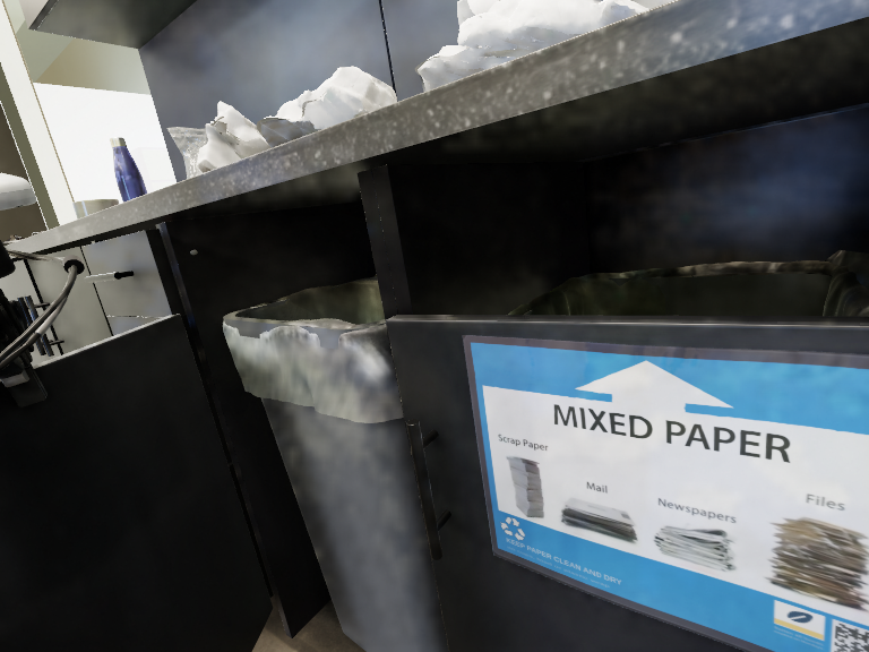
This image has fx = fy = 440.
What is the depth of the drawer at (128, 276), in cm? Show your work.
Physical size ≈ 14.3 cm
Edges: (118, 236), (139, 316)
Size in the image = √((139 - 118)² + (316 - 236)²) = 83 px
Distance = focal length × physical size / size in the image = 440 × 14.3 / 83 = 75.8 cm
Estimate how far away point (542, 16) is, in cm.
31.6
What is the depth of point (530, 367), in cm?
35.1
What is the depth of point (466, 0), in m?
0.367
